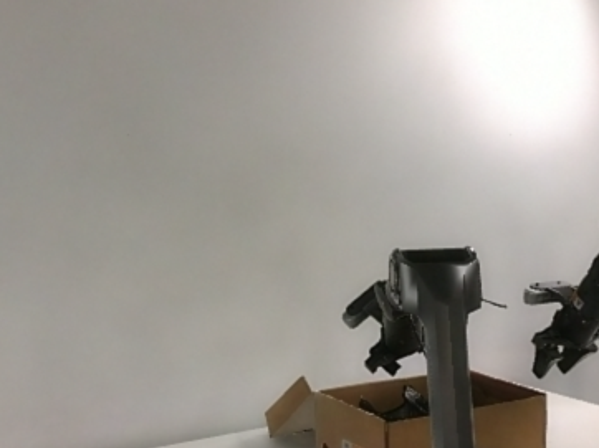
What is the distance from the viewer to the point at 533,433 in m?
1.60

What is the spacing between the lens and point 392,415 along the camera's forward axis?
5.497 feet

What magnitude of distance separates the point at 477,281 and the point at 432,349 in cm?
10.1

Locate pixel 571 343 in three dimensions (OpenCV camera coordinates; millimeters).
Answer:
(420, 185, 1531)

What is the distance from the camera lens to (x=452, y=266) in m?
1.10

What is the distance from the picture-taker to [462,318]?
1.06 meters

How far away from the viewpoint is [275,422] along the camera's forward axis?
1768 mm

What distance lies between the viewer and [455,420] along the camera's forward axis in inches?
40.66

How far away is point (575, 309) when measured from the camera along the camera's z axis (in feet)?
4.96

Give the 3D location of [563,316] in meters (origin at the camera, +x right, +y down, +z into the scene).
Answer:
(0.408, 0.144, 1.535)

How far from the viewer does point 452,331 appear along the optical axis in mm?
1054

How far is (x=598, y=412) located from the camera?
76.40 inches

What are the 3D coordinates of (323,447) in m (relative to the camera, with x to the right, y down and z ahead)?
(0.040, 0.377, 1.646)
